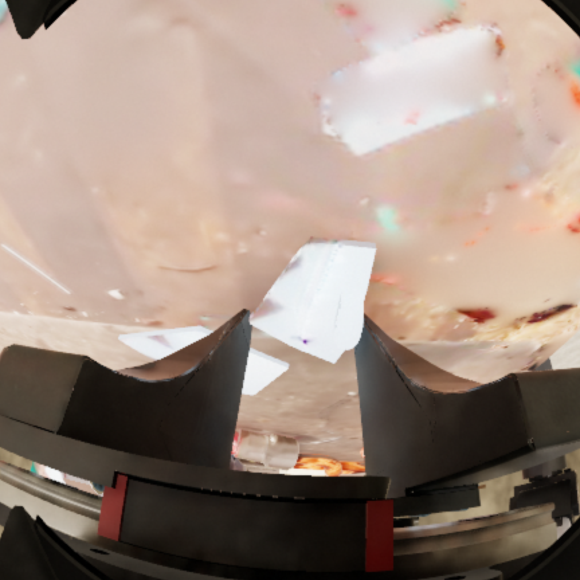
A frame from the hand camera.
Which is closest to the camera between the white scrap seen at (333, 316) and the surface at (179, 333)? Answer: the white scrap seen at (333, 316)
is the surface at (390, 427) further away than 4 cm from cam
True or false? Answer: true
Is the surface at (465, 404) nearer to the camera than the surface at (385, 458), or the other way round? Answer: the surface at (465, 404)
